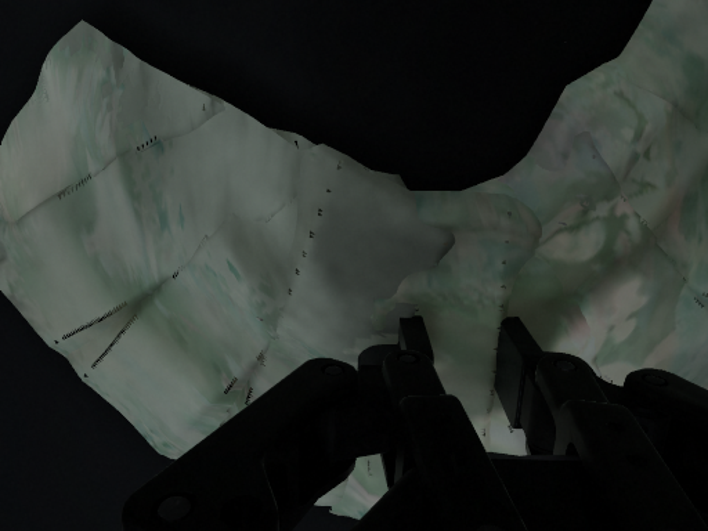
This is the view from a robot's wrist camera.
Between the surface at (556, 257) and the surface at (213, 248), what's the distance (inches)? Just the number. 4.1
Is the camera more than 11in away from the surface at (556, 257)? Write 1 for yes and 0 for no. 0
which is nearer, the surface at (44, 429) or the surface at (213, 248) surface at (213, 248)
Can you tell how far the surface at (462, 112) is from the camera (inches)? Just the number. 6.4
